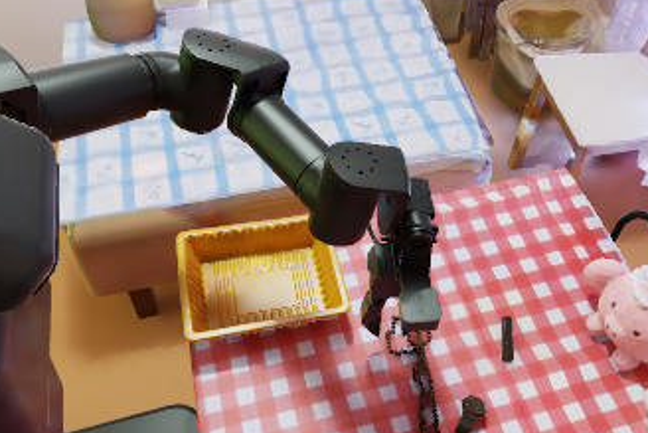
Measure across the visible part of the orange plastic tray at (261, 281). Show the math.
Physical span ≈ 25.5 cm
Opposite edges: (180, 288), (339, 266)
Span in the image = √((339 − 180)² + (288 − 266)²) = 161 px
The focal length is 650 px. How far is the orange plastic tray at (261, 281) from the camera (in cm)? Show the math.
Distance from the camera = focal length × physical span ÷ span in the image = 650 × 25.5 ÷ 161 = 103.0 cm
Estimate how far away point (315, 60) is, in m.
1.892
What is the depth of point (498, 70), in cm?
248.3
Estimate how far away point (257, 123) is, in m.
0.828
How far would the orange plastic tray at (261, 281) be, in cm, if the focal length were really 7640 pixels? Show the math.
Distance from the camera = focal length × physical span ÷ span in the image = 7640 × 25.5 ÷ 161 = 1210.1 cm
